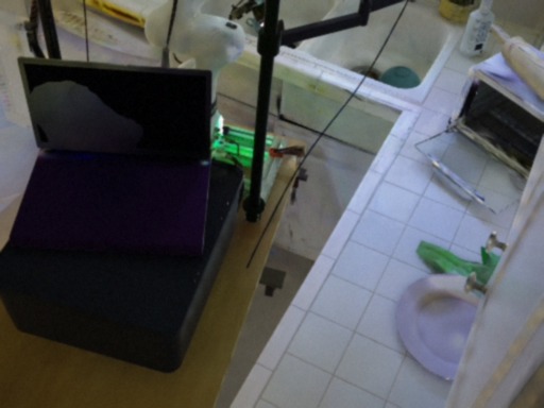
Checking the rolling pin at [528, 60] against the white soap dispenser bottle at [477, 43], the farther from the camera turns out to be the white soap dispenser bottle.
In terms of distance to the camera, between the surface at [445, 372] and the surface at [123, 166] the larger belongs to the surface at [123, 166].
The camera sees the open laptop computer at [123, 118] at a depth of 147 cm.
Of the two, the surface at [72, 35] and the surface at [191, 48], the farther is the surface at [72, 35].
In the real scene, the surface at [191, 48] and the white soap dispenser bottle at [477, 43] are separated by 93 cm, point to point.
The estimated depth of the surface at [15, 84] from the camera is 272 cm.
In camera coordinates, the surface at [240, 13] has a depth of 213 cm.
